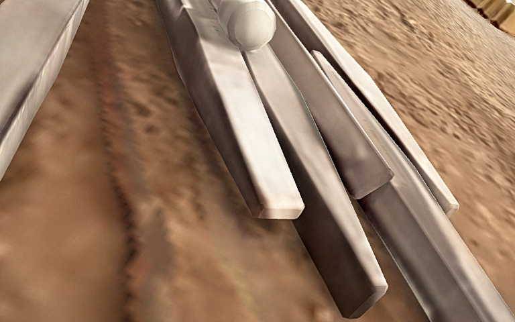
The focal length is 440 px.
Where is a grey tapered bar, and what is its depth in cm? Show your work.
Position in the image: (235, 103)
Opposite edges: (201, 120), (258, 94)
Size in pixels = sqrt((258 - 201)**2 + (120 - 94)**2) = 63 px
Physical size ~ 2.1 cm
Depth = focal length * physical size / size in pixels = 440 * 2.1 / 63 = 14.7 cm
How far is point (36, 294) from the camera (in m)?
0.09
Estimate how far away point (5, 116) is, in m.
0.10
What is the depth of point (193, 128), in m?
0.15
